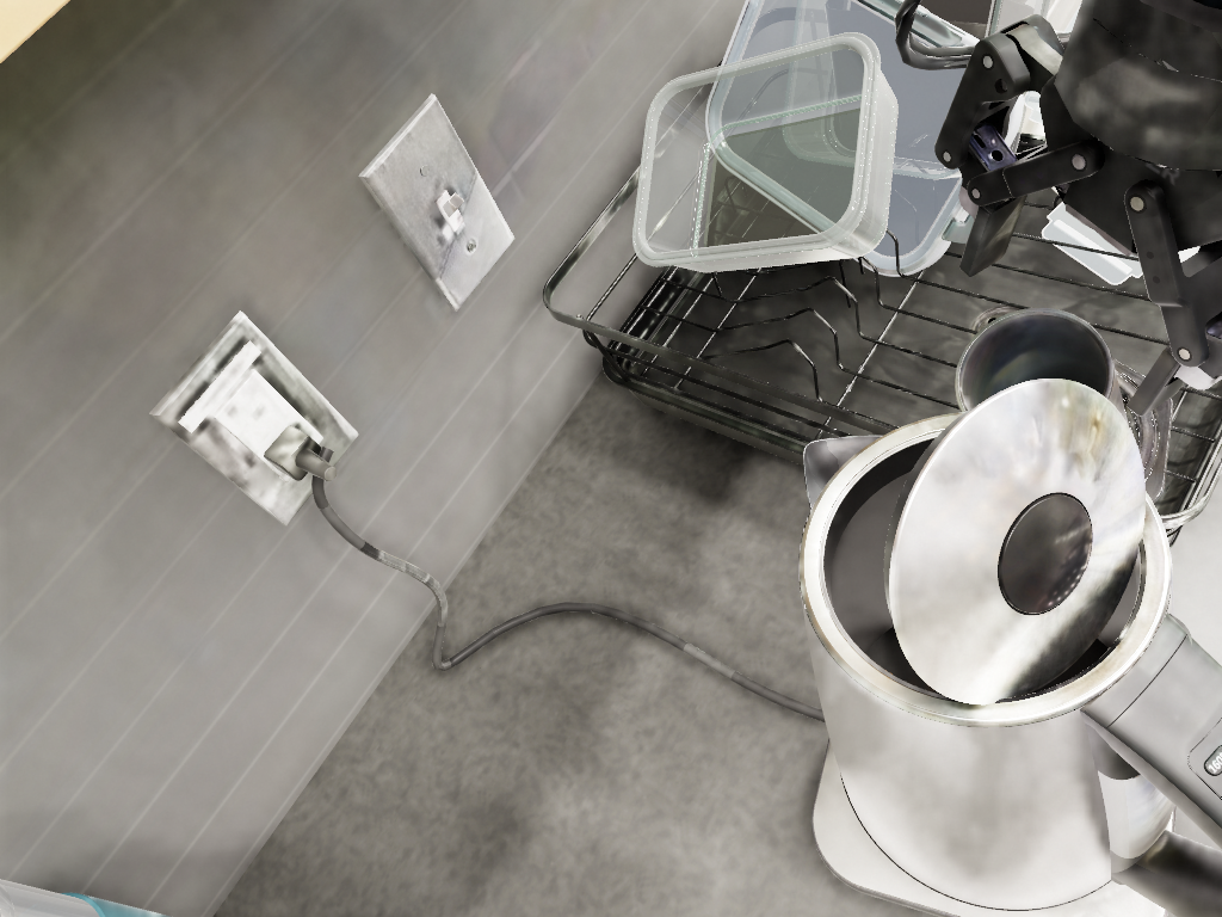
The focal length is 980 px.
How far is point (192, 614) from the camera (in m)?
0.53
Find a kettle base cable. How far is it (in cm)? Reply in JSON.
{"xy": [421, 576], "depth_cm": 60.1}
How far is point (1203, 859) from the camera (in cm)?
38.5
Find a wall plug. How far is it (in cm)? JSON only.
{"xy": [290, 445], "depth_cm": 52.2}
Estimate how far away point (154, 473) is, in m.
0.49
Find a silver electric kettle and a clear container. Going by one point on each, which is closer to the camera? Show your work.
Silver electric kettle: at (1012, 776), depth ≈ 32.9 cm
Clear container: at (755, 202), depth ≈ 66.3 cm
Depths: 32.9 < 66.3
Closer to the camera: silver electric kettle
